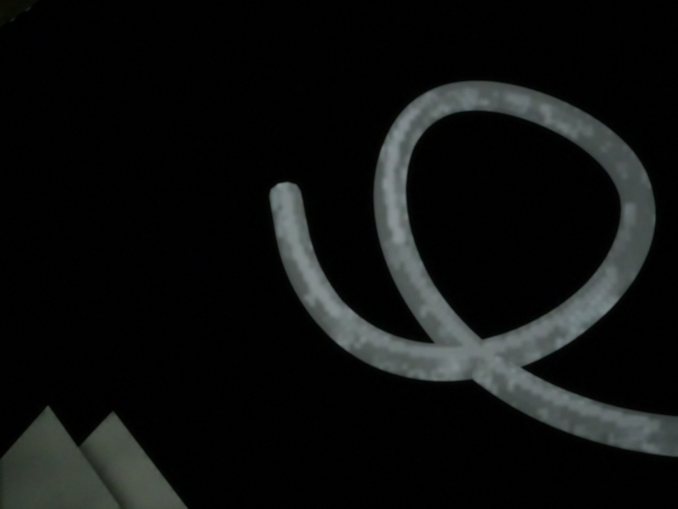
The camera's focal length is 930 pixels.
From the camera's viewpoint, the closer of pixel (423, 252) and pixel (629, 36) is pixel (423, 252).
Relative to the camera, pixel (408, 293) sits at a depth of 235mm.
Along the camera's viewing axis, pixel (418, 116) is 272mm out.
Measured point to point, pixel (423, 252) and pixel (629, 36) are 109mm apart.
